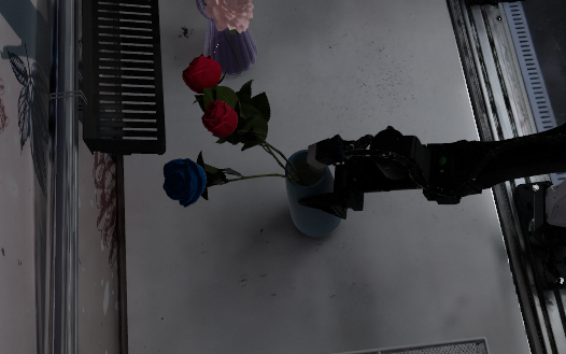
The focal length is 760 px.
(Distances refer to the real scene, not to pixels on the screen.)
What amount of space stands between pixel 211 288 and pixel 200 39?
1.710ft

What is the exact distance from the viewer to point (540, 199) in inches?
49.63

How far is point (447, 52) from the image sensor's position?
1.541m

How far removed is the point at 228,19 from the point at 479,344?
592mm

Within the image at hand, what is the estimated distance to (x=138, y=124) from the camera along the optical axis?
1.125 m

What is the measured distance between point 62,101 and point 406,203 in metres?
0.673

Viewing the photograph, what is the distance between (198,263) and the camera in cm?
139.6

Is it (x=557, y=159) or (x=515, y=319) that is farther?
(x=515, y=319)

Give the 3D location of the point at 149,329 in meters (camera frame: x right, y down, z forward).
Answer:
(-0.235, 0.267, 1.356)

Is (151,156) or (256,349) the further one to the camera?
(151,156)

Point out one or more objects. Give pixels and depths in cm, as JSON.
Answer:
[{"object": "blue rose", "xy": [178, 184], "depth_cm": 97.2}]

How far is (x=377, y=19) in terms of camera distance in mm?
1571

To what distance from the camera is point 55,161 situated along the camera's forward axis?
1015mm

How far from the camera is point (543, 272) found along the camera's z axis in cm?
131.9

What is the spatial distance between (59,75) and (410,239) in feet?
2.280

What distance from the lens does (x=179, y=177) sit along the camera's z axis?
38.52 inches

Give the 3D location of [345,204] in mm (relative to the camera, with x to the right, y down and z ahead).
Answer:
(100, 44, 1201)
